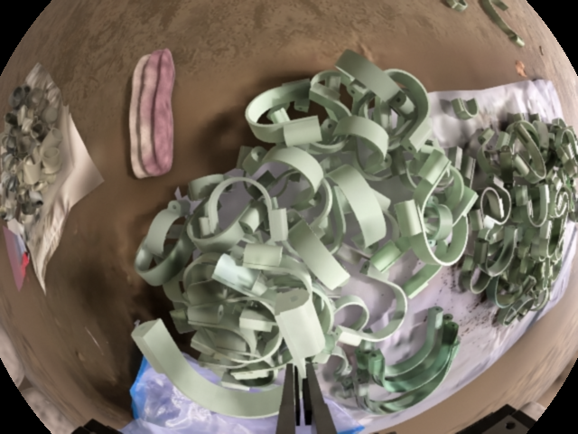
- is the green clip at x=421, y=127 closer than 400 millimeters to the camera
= yes
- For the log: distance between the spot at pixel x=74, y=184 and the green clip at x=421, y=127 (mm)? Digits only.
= 459
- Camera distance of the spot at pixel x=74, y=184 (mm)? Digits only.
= 226
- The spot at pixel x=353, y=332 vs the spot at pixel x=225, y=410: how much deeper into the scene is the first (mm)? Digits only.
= 131
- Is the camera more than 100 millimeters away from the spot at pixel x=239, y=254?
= yes
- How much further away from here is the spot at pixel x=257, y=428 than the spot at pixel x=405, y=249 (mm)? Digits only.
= 70
